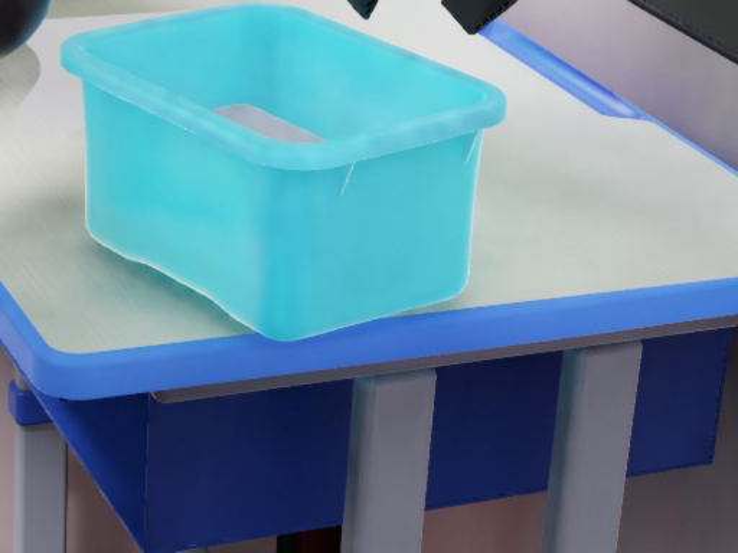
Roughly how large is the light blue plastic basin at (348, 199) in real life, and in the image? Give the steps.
Real size ~ 19.5 cm
Opposite edges: (83, 126), (472, 216)
Apparent size = sqrt((472 - 83)**2 + (216 - 126)**2) = 399 px
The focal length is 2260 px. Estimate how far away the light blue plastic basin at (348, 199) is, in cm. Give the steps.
Distance from the camera = focal length * real size / apparent size = 2260 * 19.5 / 399 = 110.5 cm
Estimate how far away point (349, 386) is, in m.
1.172
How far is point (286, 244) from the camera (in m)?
1.012
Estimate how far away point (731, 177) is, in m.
1.291
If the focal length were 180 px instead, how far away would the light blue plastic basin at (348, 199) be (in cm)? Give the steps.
Distance from the camera = focal length * real size / apparent size = 180 * 19.5 / 399 = 8.8 cm
